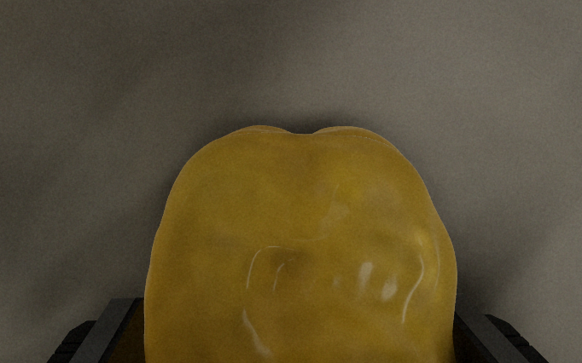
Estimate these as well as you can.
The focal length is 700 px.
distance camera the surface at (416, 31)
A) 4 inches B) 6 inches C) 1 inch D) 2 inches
B)
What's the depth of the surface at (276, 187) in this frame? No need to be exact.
5 inches
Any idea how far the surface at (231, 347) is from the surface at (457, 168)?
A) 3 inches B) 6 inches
A)
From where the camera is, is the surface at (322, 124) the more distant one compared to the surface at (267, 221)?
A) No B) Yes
B)
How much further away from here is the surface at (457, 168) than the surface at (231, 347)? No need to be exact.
2 inches
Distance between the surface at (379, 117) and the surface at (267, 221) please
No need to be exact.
2 inches
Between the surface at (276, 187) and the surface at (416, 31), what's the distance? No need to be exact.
2 inches
